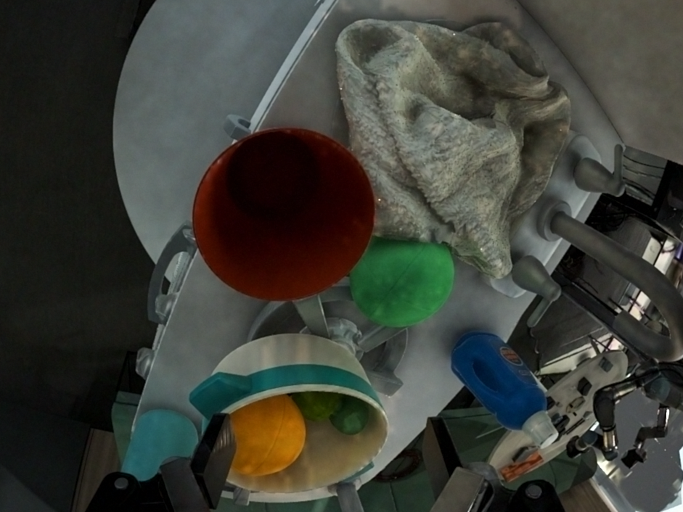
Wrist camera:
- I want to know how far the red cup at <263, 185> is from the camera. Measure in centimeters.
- About 21.7 centimeters
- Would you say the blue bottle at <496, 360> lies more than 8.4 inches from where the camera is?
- Yep
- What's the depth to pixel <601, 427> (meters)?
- About 1.021 meters
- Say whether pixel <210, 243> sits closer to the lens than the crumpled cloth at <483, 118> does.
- Yep
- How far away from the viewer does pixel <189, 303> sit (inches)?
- About 9.5 inches
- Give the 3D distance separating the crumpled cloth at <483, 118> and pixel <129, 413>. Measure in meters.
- About 1.626 meters
